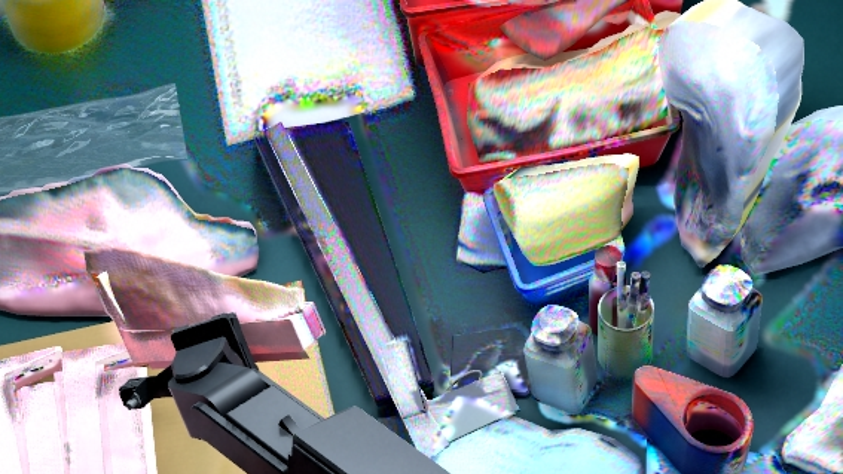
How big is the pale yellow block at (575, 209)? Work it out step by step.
Real span ≈ 15.5 cm
Opposite edges: (505, 219), (631, 202)
Span in pixels = sqrt((631 - 505)^2 + (219 - 202)^2) = 127 px
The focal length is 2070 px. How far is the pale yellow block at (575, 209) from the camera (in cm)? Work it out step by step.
Depth = focal length * real span / span in pixels = 2070 * 15.5 / 127 = 252.6 cm
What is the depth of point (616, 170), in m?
2.505
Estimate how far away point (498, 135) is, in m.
2.659
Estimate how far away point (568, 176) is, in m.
2.532
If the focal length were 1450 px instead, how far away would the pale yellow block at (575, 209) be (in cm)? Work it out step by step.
Depth = focal length * real span / span in pixels = 1450 * 15.5 / 127 = 177.0 cm
